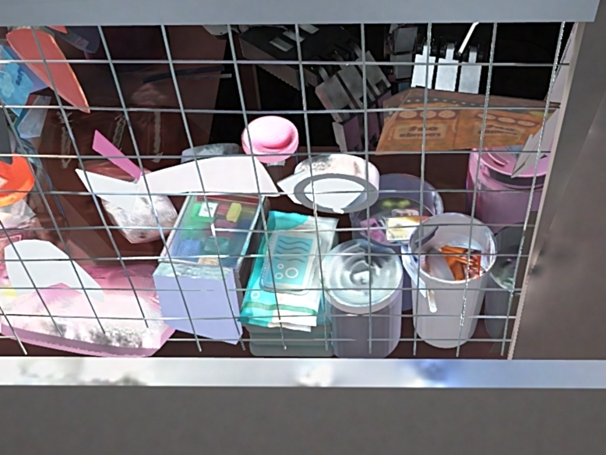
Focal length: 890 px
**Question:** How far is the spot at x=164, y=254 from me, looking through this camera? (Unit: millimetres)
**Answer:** Around 1147 mm

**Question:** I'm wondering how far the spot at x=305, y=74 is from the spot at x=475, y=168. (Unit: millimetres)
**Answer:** Around 253 mm

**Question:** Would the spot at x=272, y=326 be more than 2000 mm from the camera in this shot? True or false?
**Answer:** False

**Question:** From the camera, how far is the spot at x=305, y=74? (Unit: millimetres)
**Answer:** Around 1161 mm

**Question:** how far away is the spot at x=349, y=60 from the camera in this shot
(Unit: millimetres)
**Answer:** Around 1179 mm

